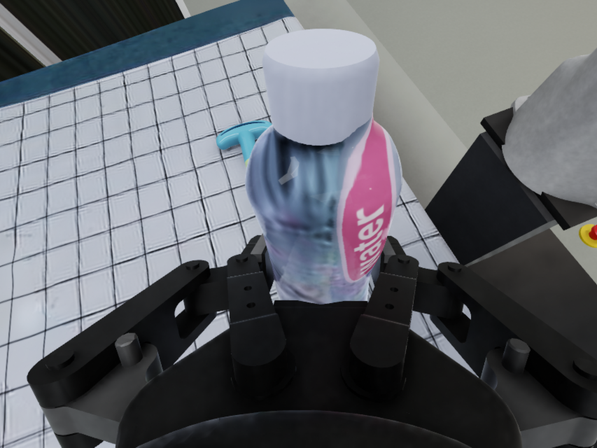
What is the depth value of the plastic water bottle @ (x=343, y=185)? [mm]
78
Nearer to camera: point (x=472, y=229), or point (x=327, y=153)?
point (x=327, y=153)
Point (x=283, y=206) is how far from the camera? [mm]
82
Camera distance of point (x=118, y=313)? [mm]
88
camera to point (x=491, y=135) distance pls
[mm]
346
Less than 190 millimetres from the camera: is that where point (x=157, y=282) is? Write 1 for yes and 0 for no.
1
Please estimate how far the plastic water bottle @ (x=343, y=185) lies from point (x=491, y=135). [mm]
379
